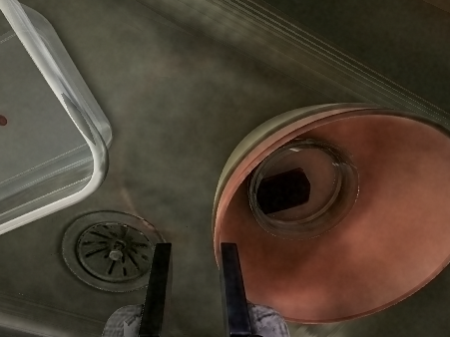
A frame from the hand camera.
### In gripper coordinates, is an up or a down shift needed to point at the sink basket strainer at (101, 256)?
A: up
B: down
B

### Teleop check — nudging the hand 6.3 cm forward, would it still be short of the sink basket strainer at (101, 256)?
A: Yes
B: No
A

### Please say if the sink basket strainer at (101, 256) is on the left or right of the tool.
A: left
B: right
A

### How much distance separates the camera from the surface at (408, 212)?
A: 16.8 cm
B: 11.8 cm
A

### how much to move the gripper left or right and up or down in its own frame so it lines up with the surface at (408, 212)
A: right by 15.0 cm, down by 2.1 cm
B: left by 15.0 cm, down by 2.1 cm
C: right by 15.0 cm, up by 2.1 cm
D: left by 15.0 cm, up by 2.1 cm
A

